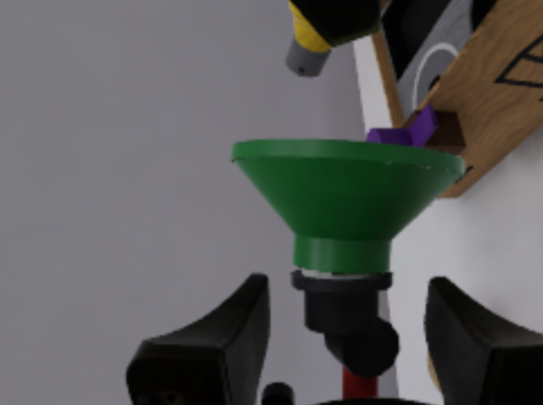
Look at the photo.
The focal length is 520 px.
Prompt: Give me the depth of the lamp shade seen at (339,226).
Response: 0.149 m.

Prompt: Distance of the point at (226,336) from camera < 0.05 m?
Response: No.

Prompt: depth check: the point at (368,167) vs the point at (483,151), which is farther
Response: The point at (483,151).

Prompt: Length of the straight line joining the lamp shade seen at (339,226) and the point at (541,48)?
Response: 0.150 m.

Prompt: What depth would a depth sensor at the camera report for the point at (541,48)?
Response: 0.216 m.

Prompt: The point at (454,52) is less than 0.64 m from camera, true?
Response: Yes.

